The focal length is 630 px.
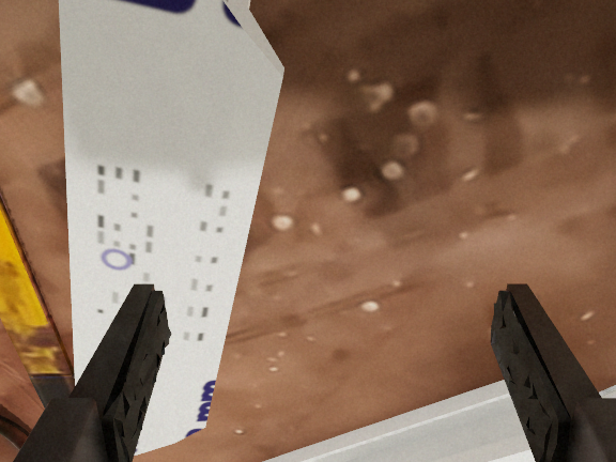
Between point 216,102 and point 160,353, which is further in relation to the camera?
point 216,102

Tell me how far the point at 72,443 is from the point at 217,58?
97 mm

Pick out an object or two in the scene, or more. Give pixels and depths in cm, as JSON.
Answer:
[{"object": "yellow handled blade", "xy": [19, 289], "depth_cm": 26.5}]

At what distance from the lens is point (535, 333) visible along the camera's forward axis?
0.122 m

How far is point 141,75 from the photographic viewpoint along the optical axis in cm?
15.9

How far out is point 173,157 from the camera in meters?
0.176

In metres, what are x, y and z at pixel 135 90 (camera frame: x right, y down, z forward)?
(-0.045, -0.036, 0.162)

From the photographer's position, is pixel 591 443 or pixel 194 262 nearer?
pixel 591 443

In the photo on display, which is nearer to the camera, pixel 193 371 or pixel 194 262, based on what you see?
pixel 194 262

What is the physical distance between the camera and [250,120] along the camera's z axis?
6.62 inches

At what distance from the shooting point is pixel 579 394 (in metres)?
0.108

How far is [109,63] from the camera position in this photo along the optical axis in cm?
15.7

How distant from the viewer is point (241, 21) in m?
0.150

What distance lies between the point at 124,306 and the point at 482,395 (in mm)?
223

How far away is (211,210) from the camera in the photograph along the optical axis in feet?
0.617

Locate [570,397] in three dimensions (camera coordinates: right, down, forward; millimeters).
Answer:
(45, 29, 107)

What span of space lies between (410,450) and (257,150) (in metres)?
0.214

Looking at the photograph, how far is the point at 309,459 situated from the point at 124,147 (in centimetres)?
23.4
